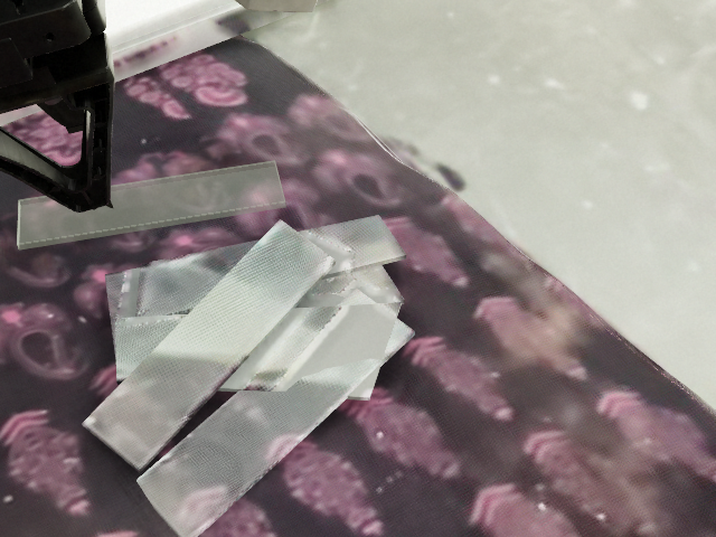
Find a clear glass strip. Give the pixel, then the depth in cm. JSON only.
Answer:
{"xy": [236, 195], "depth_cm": 39.2}

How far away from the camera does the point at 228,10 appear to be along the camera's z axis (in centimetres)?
48.5

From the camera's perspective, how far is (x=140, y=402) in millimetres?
323

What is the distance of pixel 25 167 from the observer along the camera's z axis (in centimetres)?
33.1

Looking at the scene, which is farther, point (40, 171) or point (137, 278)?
point (137, 278)

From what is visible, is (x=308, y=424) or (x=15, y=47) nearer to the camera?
(x=15, y=47)

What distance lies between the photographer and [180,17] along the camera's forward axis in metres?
0.475

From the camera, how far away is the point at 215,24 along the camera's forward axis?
484 millimetres

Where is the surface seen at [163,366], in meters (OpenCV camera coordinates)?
(-0.065, 0.033, 0.330)

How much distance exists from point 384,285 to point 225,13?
197 mm

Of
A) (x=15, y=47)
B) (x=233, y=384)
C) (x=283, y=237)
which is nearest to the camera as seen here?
(x=15, y=47)

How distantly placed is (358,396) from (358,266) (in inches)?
2.09

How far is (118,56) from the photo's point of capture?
457 millimetres

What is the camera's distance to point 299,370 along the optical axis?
334mm

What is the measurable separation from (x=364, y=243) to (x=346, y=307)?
31 mm

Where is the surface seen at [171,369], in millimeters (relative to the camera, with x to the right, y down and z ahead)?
(-63, 34, 330)

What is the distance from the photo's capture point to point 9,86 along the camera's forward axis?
29.2 centimetres
